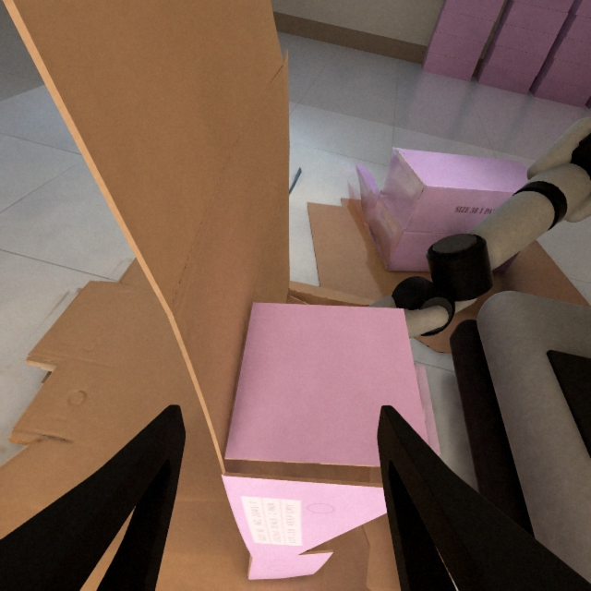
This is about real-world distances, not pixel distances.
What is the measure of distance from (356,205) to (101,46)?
3.318 feet

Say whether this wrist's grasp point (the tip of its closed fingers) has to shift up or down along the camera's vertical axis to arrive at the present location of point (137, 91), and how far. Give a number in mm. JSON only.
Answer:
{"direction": "up", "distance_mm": 94}

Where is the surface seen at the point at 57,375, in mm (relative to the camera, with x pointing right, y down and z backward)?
(-291, 98, -480)

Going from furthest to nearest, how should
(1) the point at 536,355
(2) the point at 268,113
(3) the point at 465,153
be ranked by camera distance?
(3) the point at 465,153 > (1) the point at 536,355 > (2) the point at 268,113

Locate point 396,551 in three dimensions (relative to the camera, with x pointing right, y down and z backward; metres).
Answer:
(0.026, 0.066, -0.102)

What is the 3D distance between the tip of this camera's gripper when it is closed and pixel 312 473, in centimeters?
36.2

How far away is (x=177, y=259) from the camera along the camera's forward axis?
0.420 feet

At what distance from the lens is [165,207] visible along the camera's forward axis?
4.81 inches

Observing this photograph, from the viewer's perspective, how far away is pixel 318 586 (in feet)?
1.20

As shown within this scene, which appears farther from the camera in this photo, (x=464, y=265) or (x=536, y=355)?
(x=536, y=355)

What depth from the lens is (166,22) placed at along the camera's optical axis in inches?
5.08

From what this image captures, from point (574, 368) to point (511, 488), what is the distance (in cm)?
15.7

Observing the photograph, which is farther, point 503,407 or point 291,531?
point 503,407

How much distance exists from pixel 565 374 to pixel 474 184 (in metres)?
0.45

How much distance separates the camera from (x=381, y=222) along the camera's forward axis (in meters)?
0.90

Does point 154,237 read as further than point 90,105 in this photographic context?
Yes

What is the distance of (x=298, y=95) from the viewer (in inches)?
66.26

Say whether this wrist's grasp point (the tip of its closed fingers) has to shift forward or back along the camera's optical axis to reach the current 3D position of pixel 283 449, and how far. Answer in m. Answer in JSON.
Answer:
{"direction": "forward", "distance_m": 0.069}

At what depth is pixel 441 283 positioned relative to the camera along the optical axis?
17.26 inches

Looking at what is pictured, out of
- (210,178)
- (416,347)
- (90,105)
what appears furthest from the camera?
(416,347)

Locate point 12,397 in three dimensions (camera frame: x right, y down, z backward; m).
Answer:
(-0.388, 0.140, -0.537)

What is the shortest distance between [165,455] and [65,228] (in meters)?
0.85

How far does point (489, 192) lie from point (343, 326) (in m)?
0.67

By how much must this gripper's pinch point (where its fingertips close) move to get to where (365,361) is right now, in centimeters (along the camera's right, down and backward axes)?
(4.4, 0.0, -10.3)

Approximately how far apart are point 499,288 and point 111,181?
94.3 centimetres

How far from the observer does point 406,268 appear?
88.0cm

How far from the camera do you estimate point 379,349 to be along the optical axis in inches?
8.98
